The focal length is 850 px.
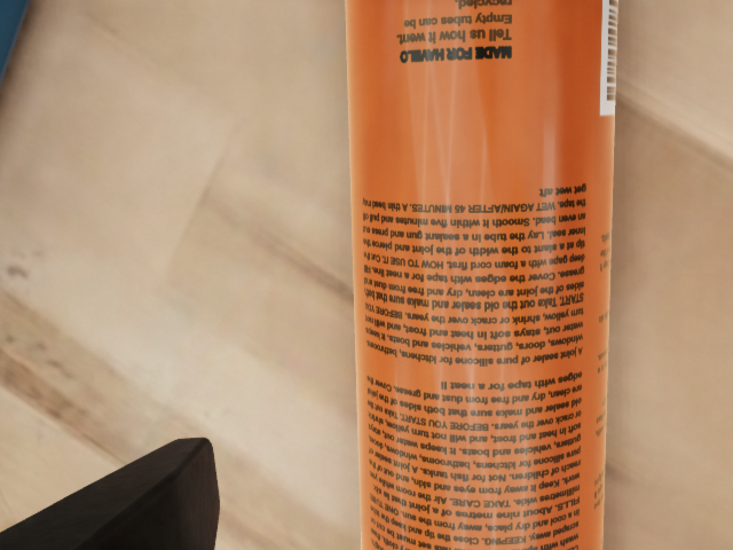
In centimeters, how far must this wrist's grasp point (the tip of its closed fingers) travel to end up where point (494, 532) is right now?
4.6

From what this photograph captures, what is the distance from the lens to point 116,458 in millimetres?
220

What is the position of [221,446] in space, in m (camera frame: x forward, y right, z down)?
(0.211, -0.036, 0.042)

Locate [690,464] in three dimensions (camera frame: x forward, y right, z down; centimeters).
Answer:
(18.3, 7.0, 4.1)

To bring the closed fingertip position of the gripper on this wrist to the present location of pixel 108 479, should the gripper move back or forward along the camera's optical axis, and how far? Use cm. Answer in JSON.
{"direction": "back", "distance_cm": 1.7}

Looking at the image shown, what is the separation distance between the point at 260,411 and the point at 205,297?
0.031 meters

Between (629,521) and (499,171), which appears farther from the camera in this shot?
(629,521)

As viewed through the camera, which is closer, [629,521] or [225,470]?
[629,521]

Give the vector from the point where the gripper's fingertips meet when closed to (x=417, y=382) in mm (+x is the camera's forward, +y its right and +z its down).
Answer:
(40, -8, -4)

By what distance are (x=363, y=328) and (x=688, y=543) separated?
9.2 centimetres

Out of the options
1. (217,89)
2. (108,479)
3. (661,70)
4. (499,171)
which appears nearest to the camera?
(108,479)

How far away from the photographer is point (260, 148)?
19.4 cm

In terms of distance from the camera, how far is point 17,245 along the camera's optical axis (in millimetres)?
215

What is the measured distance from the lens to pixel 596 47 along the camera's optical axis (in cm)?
13.8

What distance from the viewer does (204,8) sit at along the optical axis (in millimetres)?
191

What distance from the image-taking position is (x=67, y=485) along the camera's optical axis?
225 mm

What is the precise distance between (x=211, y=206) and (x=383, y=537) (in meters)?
0.087

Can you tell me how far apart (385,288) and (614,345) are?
0.063 metres

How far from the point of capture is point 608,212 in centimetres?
14.9

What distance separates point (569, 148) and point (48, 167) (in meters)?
0.132

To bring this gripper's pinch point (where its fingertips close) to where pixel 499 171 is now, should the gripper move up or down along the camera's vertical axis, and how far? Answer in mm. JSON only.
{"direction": "up", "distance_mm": 39}

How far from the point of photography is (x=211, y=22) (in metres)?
0.192

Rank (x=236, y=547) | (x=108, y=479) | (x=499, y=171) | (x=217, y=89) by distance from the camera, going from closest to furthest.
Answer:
(x=108, y=479), (x=499, y=171), (x=217, y=89), (x=236, y=547)

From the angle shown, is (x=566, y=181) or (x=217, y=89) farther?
(x=217, y=89)

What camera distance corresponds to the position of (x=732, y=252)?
0.173m

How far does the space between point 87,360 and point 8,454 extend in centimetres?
3.8

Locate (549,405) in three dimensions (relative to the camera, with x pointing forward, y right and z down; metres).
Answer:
(0.144, 0.031, 0.022)
